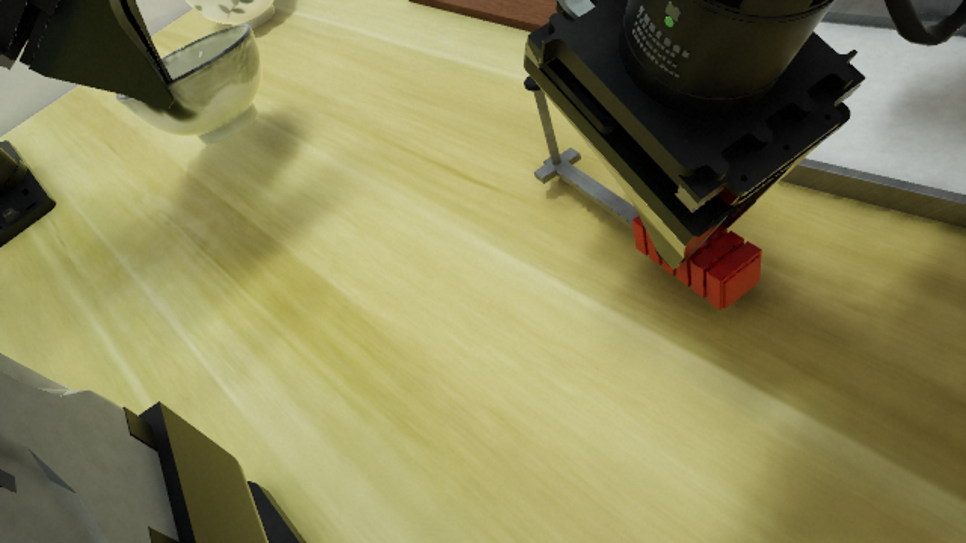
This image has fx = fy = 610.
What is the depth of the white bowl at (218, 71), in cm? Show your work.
True size ≈ 9.7 cm
Opposite edges: (144, 122), (261, 64)
Size in the image = √((261 - 144)² + (122 - 64)²) = 131 px
Depth = focal length × true size / size in the image = 610 × 9.7 / 131 = 45.2 cm
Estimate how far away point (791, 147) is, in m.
0.21
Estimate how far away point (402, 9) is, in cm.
62.5
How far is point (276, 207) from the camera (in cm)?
47.3
